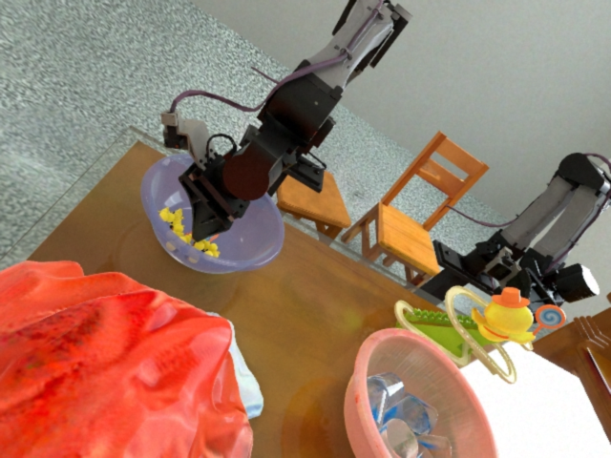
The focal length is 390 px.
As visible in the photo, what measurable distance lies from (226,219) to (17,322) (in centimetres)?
32.3

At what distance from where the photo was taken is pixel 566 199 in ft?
3.122

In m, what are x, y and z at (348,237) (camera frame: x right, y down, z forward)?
(0.196, 0.037, 1.785)

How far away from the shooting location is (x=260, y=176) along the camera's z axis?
1.479 feet

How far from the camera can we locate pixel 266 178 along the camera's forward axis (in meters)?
0.450

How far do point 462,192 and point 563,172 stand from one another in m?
0.671

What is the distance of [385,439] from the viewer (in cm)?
51.1

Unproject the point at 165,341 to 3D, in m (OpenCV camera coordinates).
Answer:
(-0.106, 0.085, 0.298)

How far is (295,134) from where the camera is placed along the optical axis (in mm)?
506

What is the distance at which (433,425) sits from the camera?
1.972 feet

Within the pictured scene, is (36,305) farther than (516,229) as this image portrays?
No

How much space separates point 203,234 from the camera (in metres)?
0.603

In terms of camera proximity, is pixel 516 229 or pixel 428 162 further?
pixel 428 162

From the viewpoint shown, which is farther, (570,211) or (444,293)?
(444,293)

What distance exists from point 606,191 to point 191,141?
88.0 cm

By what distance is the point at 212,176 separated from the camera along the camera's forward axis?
54.7 centimetres

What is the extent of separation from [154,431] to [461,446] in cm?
51.9

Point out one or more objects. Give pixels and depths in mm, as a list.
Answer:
- toy lollipop (553,315): 642 mm
- orange toy hat (509,295): 639 mm
- toy slide track (446,328): 735 mm
- small wooden chair (391,224): 1561 mm
